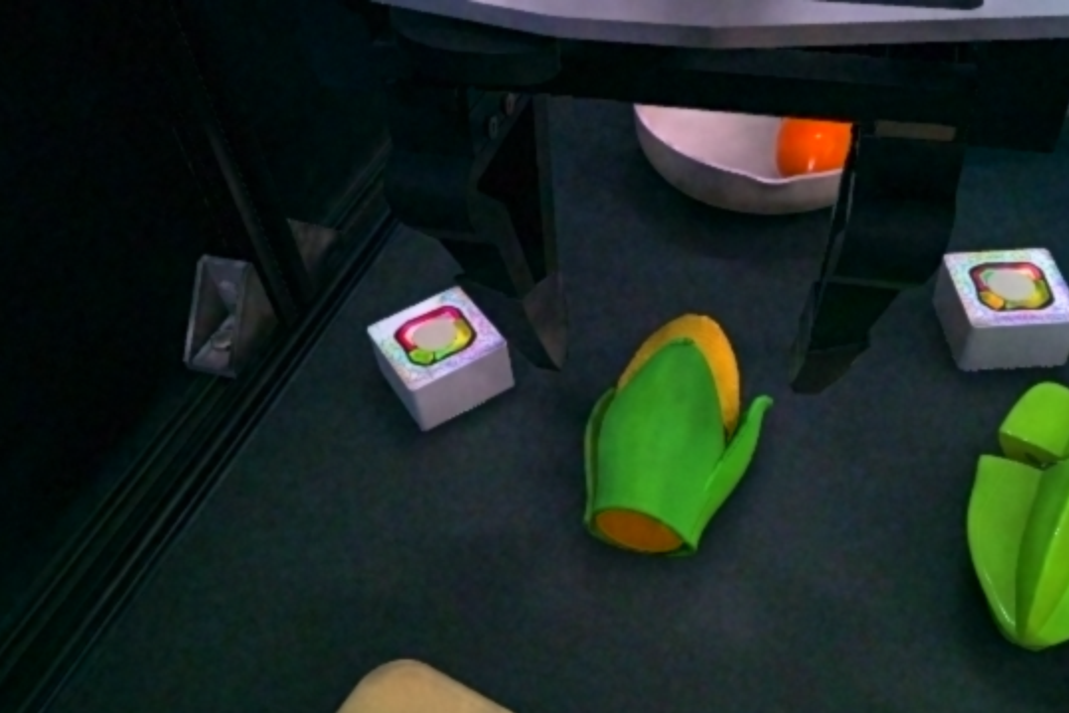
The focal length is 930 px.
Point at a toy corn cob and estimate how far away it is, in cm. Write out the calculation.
Location: (668, 465)
Endpoints: (606, 541), (711, 371)
Apparent size = √((711 − 606)² + (541 − 371)²) = 200 px
Actual size ≈ 6.0 cm
Distance = focal length × actual size ÷ apparent size = 930 × 6.0 ÷ 200 = 27.9 cm
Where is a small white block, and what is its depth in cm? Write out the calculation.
Location: (1006, 302)
Endpoints: (1004, 250), (1010, 367)
Apparent size = √((1010 − 1004)² + (367 − 250)²) = 117 px
Actual size ≈ 4.3 cm
Distance = focal length × actual size ÷ apparent size = 930 × 4.3 ÷ 117 = 34.2 cm
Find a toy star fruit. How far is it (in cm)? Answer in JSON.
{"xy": [1030, 537], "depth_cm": 24.4}
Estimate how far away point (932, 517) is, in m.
0.28
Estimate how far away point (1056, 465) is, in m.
0.25
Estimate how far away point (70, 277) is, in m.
0.27
